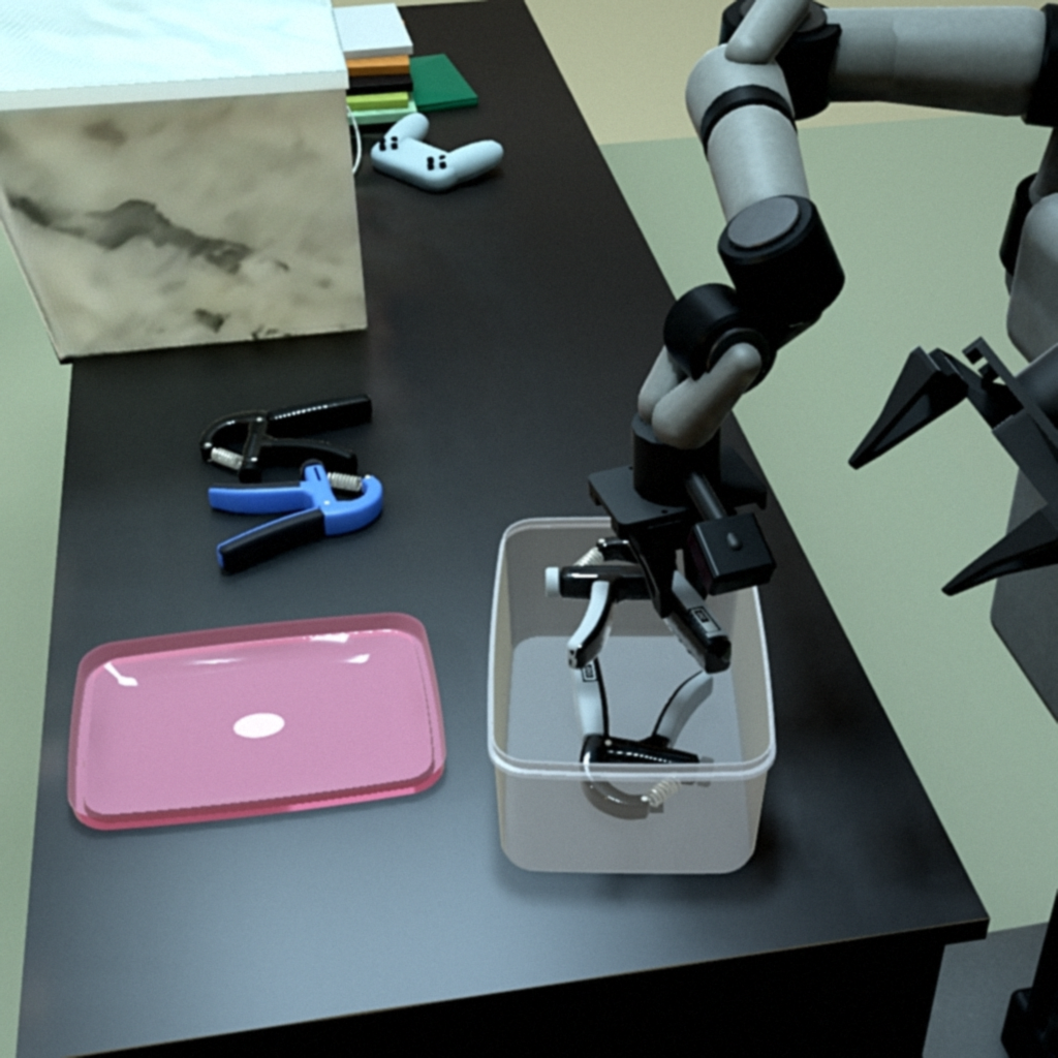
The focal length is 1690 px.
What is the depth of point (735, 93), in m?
1.133
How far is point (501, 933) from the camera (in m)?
1.076
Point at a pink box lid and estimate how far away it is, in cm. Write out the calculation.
Location: (272, 685)
Endpoints: (69, 740), (440, 699)
Apparent size = √((440 − 69)² + (740 − 699)²) = 373 px
True size ≈ 26.9 cm
Distance = focal length × true size / apparent size = 1690 × 26.9 / 373 = 121.9 cm
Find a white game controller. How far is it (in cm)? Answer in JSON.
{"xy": [405, 139], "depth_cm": 200.5}
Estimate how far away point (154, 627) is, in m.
1.325
